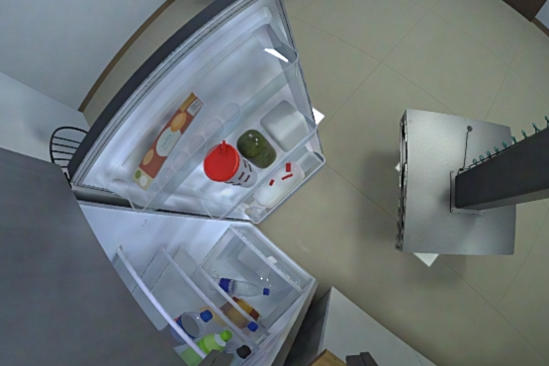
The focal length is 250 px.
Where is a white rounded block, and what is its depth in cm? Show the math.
Pixel: (291, 120)
Endpoints: (271, 138), (300, 112)
Size in pixels = √((300 - 271)² + (138 - 112)²) = 39 px
Actual size ≈ 10.7 cm
Distance from the camera = focal length · actual size / size in pixels = 250 · 10.7 / 39 = 68.6 cm
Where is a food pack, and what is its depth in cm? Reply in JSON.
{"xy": [191, 114], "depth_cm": 43.4}
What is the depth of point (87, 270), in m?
0.218
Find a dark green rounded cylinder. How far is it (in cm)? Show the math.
Pixel: (251, 151)
Endpoints: (246, 159), (265, 139)
Size in pixels = √((265 - 246)² + (159 - 139)²) = 28 px
Actual size ≈ 7.2 cm
Distance from the camera = focal length · actual size / size in pixels = 250 · 7.2 / 28 = 64.3 cm
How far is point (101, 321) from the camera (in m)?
0.181
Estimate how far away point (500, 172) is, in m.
0.565
